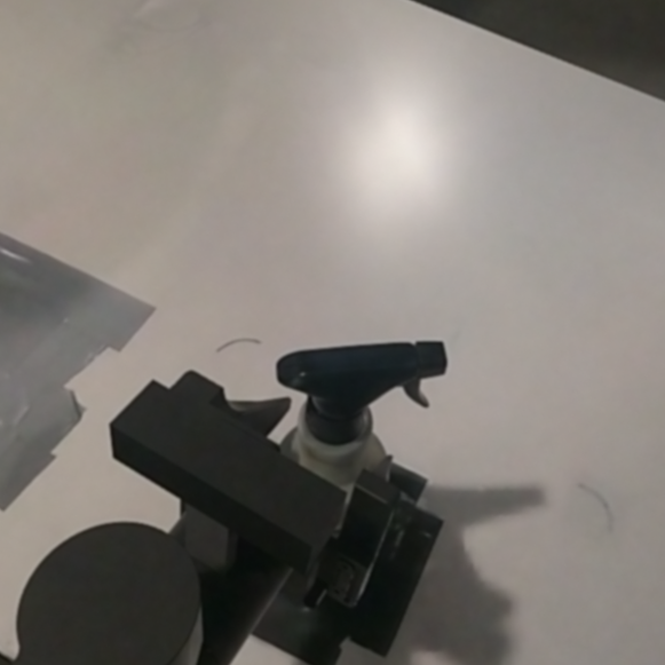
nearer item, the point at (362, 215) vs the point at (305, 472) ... The point at (305, 472)
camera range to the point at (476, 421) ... 66.2 centimeters
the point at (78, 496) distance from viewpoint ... 61.1 centimeters
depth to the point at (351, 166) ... 80.9 centimeters
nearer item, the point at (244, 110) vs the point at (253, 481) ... The point at (253, 481)
